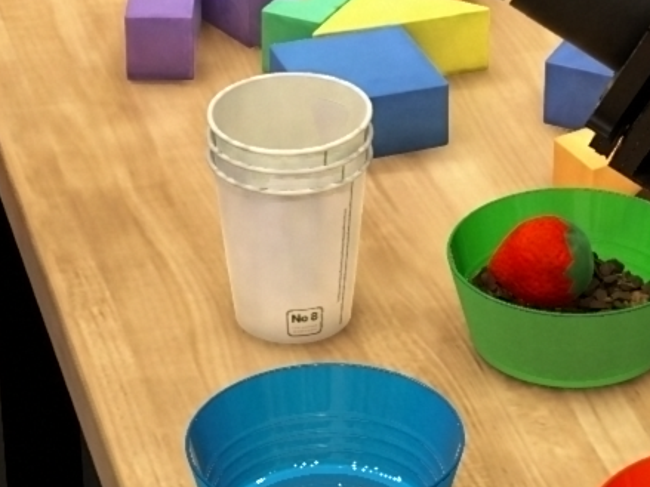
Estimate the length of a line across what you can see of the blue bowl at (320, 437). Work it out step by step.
True size: about 10.9 cm
Edge pixels: (194, 477), (454, 477)
Apparent size = 454 - 194 = 260 px
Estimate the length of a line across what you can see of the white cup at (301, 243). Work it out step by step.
True size: about 6.4 cm
Edge pixels: (223, 244), (359, 243)
Apparent size = sqrt((359 - 223)^2 + (244 - 243)^2) = 136 px
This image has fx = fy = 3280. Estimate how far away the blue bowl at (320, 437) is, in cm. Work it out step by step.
Depth = focal length * true size / apparent size = 3280 * 10.9 / 260 = 137.5 cm
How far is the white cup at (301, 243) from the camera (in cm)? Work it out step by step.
Depth = focal length * true size / apparent size = 3280 * 6.4 / 136 = 154.4 cm
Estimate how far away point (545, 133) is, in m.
1.752
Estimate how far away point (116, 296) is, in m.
1.601
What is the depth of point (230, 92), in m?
1.556
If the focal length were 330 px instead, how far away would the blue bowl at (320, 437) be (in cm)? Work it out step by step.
Depth = focal length * true size / apparent size = 330 * 10.9 / 260 = 13.8 cm
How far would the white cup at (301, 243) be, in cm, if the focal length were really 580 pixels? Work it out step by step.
Depth = focal length * true size / apparent size = 580 * 6.4 / 136 = 27.3 cm
